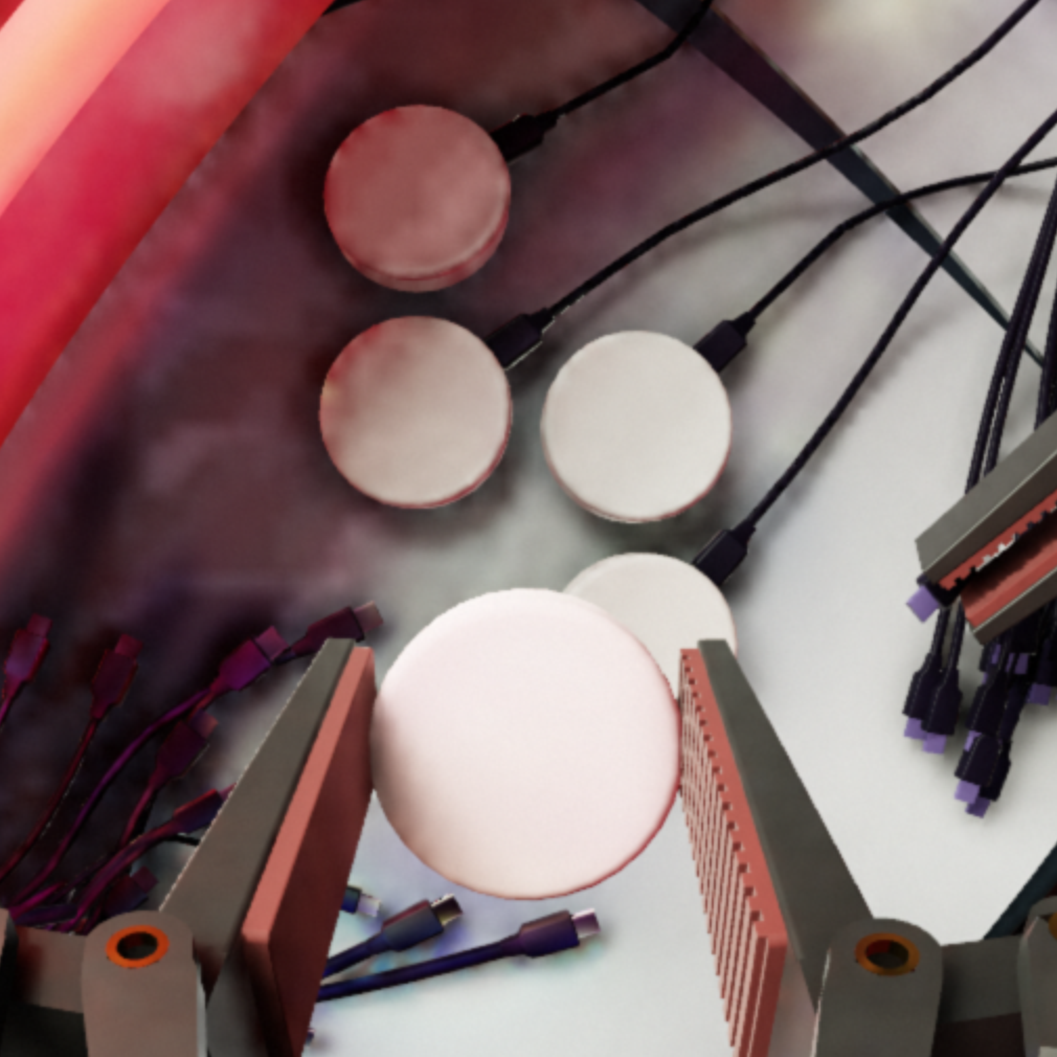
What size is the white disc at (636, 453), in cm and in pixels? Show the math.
Actual size ≈ 4.9 cm
Opposite edges: (636, 330), (636, 522)
Apparent size = 522 - 330 = 192 px
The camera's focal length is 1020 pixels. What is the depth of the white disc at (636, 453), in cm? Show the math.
Depth = focal length × actual size / apparent size = 1020 × 4.9 / 192 = 26.0 cm
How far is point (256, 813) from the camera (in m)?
0.110
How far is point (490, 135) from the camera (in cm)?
26.5
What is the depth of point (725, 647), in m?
0.155
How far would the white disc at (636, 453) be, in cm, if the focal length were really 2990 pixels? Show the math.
Depth = focal length × actual size / apparent size = 2990 × 4.9 / 192 = 76.3 cm
